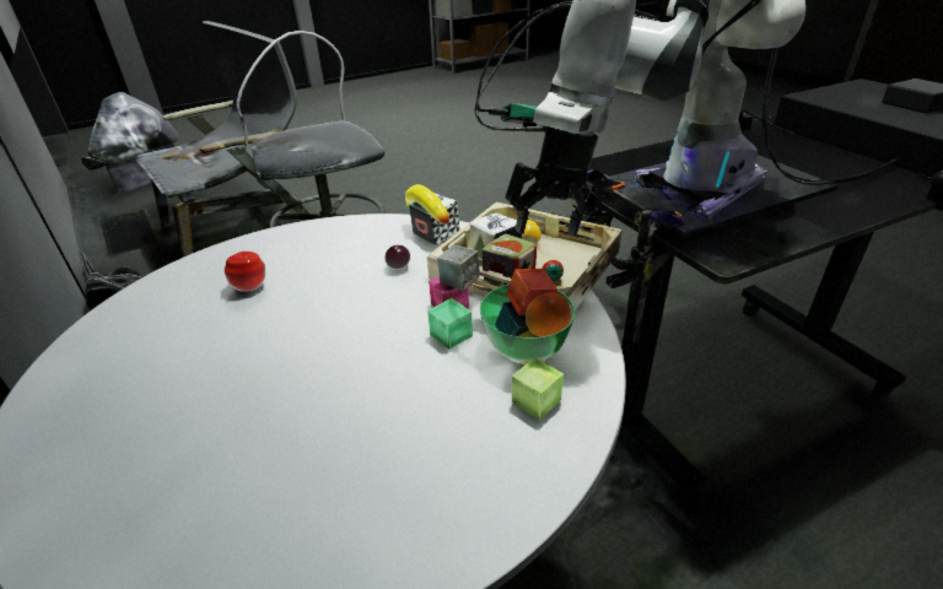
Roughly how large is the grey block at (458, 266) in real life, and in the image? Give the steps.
Real size ≈ 8.2 cm
Endpoints: (458, 245), (458, 289)
Size in the image = 289 - 245 = 44 px
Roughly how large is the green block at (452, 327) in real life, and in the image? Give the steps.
Real size ≈ 7.5 cm
Endpoints: (440, 303), (460, 342)
Size in the image = √((460 - 440)² + (342 - 303)²) = 44 px
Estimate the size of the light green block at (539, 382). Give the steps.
Real size ≈ 7.4 cm
Endpoints: (523, 409), (550, 366)
Size in the image = √((550 - 523)² + (409 - 366)²) = 51 px
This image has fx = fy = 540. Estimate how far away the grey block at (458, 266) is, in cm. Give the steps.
Distance from the camera = focal length · real size / size in the image = 540 · 8.2 / 44 = 100.6 cm
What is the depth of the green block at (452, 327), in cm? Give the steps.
Distance from the camera = focal length · real size / size in the image = 540 · 7.5 / 44 = 92.0 cm
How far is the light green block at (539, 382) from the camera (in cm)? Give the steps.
Distance from the camera = focal length · real size / size in the image = 540 · 7.4 / 51 = 78.4 cm
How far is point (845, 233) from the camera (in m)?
1.09
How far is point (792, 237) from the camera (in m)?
1.09
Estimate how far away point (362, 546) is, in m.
0.63
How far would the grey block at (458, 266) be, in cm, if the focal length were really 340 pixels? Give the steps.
Distance from the camera = focal length · real size / size in the image = 340 · 8.2 / 44 = 63.4 cm
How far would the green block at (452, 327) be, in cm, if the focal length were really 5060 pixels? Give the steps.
Distance from the camera = focal length · real size / size in the image = 5060 · 7.5 / 44 = 862.5 cm
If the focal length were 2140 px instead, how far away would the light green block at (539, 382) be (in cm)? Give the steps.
Distance from the camera = focal length · real size / size in the image = 2140 · 7.4 / 51 = 310.5 cm
